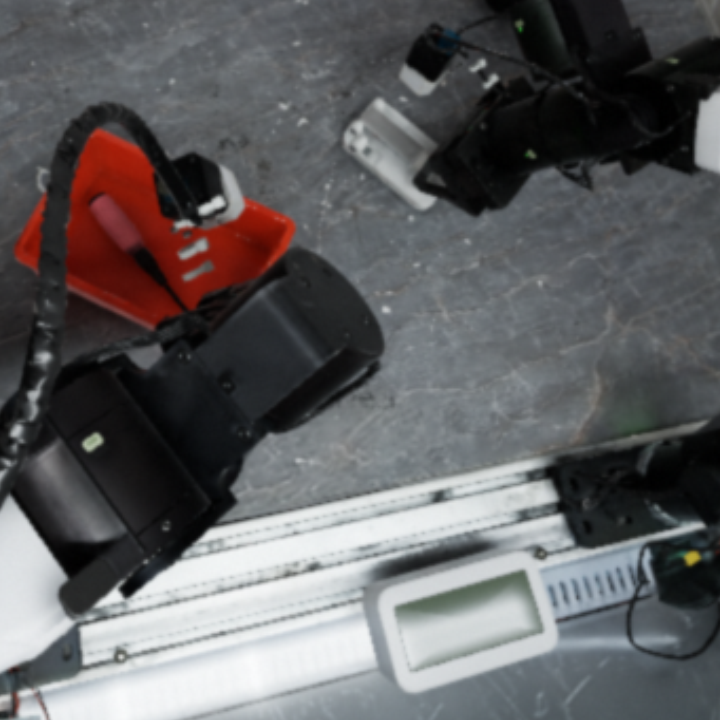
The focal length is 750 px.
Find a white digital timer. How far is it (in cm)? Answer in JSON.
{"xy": [505, 609], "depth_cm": 57.0}
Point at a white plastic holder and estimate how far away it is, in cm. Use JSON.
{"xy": [387, 140], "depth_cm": 72.0}
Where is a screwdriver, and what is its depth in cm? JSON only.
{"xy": [104, 214], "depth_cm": 65.6}
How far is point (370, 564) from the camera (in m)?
0.617
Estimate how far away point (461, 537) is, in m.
0.635
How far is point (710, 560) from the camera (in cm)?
66.6
